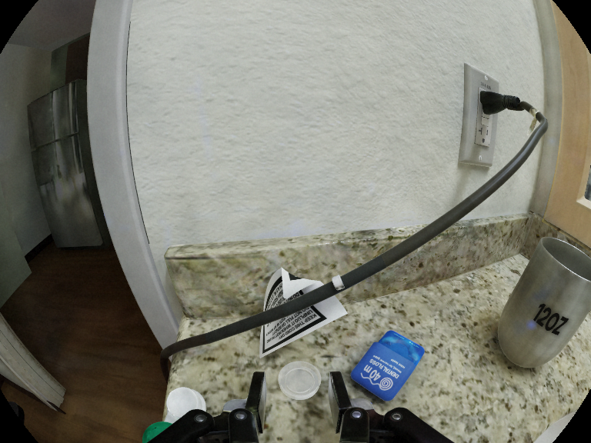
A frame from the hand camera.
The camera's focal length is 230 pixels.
### Could you tell me how far apart the blue floss container at 384,379 and pixel 275,127 really are (cm)?
20.2 centimetres

### Tell me the distance between the camera and the blue floss container at 384,379. (in cm)
13.2 centimetres

### Length of the straight line joining the silver metal cup at 547,274 and the black power cable at 260,319 (cm)?
21.8 centimetres

### distance from camera to the silver metal cup at 547,274 (cm)?
10.0 centimetres

### Which lies at a shorter distance from the camera: the black power cable at 260,319 or pixel 232,220?
The black power cable at 260,319

